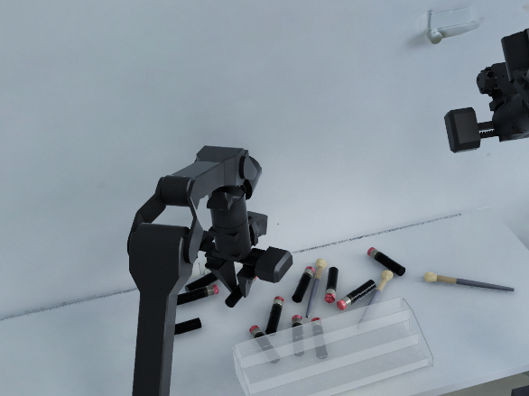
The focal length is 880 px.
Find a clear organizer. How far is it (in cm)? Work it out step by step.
Position in the image: (370, 345)
Opposite edges: (240, 384), (420, 328)
Size in pixels = √((420 − 240)² + (384 − 328)²) = 189 px
Actual size ≈ 29.8 cm
Depth = focal length × actual size / size in pixels = 880 × 29.8 / 189 = 138.8 cm
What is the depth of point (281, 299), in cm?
149.0
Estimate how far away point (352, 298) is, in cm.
148.1
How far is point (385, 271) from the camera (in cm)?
154.0
